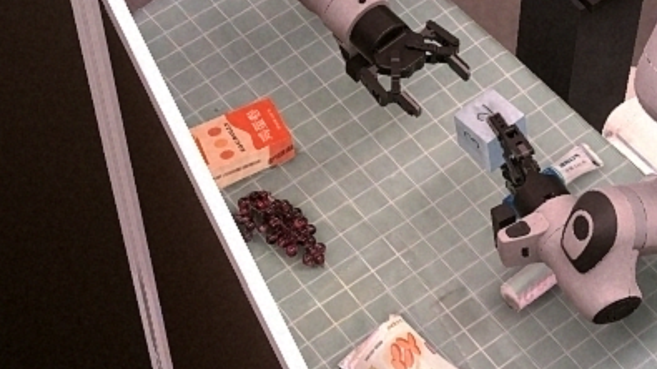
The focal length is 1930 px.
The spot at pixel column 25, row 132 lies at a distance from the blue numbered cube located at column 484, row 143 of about 67 cm.
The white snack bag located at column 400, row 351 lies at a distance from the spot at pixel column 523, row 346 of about 18 cm.
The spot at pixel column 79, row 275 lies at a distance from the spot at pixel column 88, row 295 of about 4 cm.
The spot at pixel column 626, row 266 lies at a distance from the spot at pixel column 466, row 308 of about 36 cm.
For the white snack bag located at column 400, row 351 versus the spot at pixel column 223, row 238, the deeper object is the white snack bag located at column 400, row 351.
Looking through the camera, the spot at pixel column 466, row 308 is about 273 cm away.
